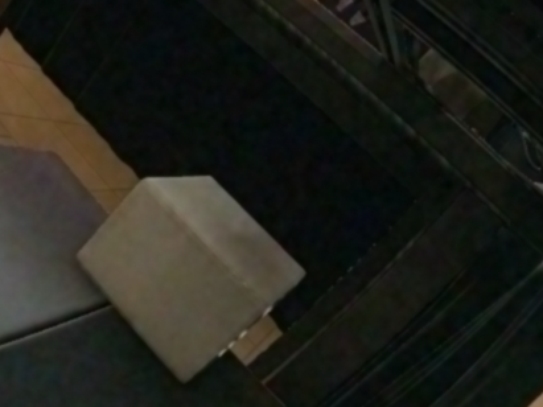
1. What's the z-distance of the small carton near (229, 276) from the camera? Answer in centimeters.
Roughly 36.2 centimeters from the viewpoint.
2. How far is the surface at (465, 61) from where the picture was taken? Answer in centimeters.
Close to 22.2 centimeters.
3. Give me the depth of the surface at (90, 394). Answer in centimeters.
Approximately 30.2 centimeters.
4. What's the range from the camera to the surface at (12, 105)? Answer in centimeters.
171.7 centimeters from the camera.
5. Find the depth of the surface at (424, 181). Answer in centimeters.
110.2 centimeters.
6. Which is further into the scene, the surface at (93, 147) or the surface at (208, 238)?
The more distant is the surface at (93, 147).
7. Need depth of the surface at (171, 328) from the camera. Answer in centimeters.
37.5 centimeters.
